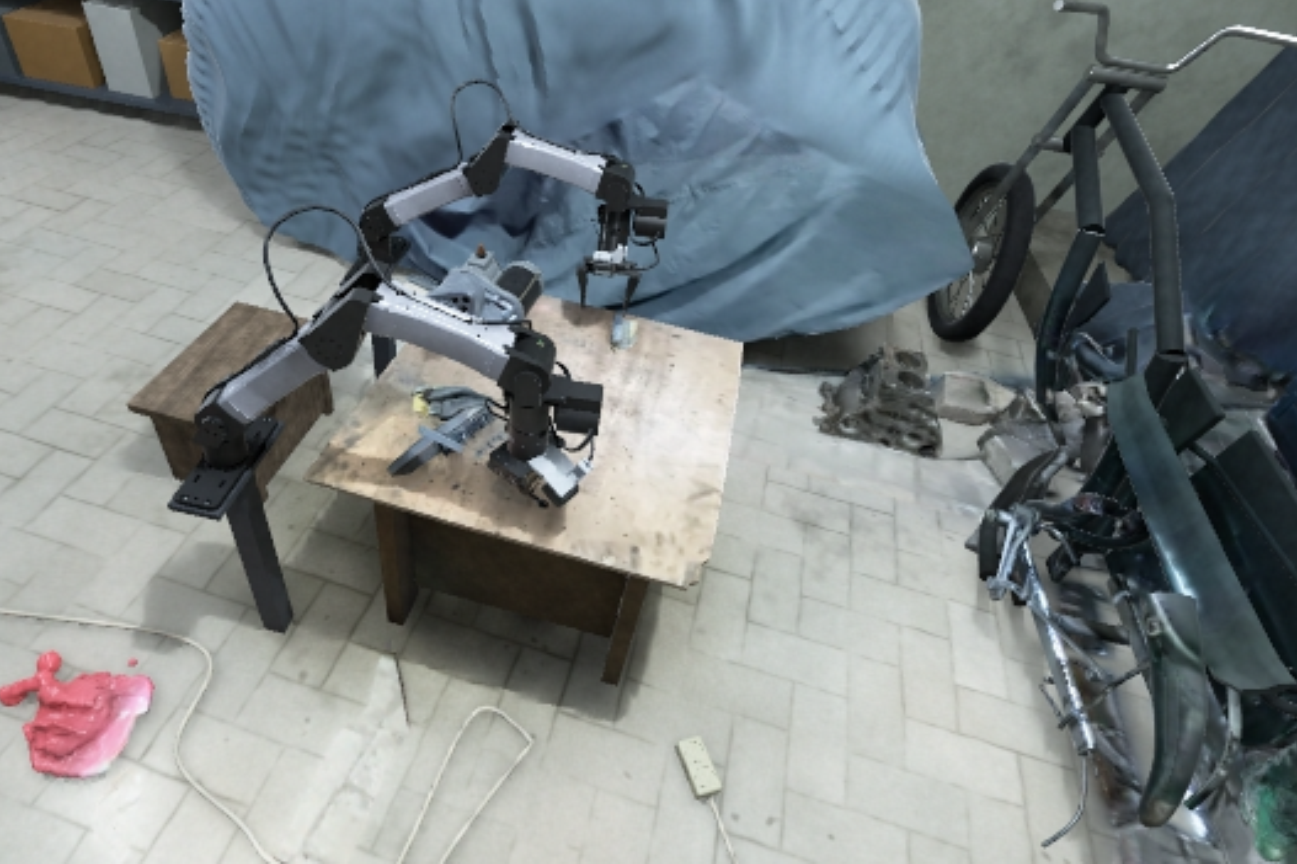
Operator: Where along the depth axis is the red plastic bag at [62, 729], counting from the camera, in m? Return JSON.
Robot: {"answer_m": 1.26}
Operator: I need the width of the engine block at [899, 404]. Measure in m. Return JSON.
Robot: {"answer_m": 0.31}
Operator: What's the distance to the engine block at [899, 404] from the camera position, in m? Return JSON.
Robot: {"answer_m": 1.97}
